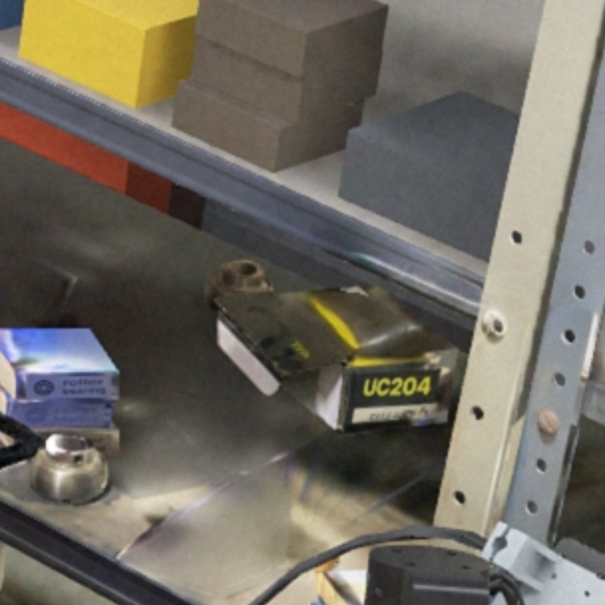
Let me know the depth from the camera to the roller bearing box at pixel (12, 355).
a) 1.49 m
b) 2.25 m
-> b
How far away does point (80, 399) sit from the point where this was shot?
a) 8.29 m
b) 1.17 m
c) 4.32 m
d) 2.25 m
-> d
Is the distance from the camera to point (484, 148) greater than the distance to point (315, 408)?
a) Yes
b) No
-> b
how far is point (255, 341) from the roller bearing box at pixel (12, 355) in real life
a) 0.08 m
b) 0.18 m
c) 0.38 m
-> b
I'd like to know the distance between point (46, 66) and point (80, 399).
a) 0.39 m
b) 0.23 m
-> b
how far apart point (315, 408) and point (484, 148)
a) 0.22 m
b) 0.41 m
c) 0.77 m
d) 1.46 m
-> b
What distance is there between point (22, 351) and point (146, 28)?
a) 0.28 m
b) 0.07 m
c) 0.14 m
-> a
